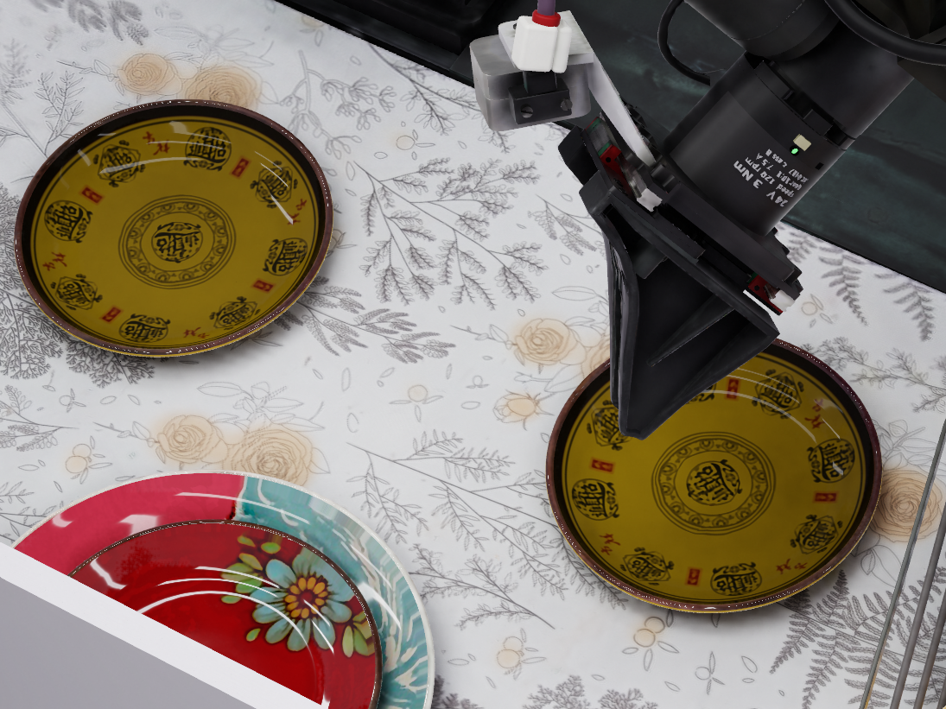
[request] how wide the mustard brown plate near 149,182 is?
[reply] Somewhere near 0.15 m.
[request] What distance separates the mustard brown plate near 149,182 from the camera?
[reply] Roughly 1.77 m from the viewpoint.
